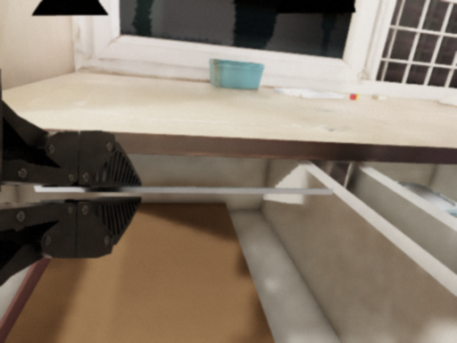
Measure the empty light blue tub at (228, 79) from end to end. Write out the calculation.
True span ~ 13.2 cm
Edge pixels: (209, 72), (261, 77)
Span in the image = sqrt((261 - 209)**2 + (77 - 72)**2) = 52 px
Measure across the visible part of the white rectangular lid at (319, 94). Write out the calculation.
True span ~ 19.8 cm
Edge pixels: (274, 90), (346, 97)
Span in the image = sqrt((346 - 274)**2 + (97 - 90)**2) = 72 px
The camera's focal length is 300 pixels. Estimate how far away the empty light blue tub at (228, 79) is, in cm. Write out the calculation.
Distance = focal length * true span / span in the image = 300 * 13.2 / 52 = 76.2 cm
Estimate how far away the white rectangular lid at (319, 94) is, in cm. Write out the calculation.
Distance = focal length * true span / span in the image = 300 * 19.8 / 72 = 82.5 cm
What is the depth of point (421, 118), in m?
0.594
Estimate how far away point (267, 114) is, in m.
0.461
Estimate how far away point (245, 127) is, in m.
0.365
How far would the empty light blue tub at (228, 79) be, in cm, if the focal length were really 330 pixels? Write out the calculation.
Distance = focal length * true span / span in the image = 330 * 13.2 / 52 = 83.8 cm
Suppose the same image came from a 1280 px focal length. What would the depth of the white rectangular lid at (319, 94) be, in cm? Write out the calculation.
Distance = focal length * true span / span in the image = 1280 * 19.8 / 72 = 352.0 cm
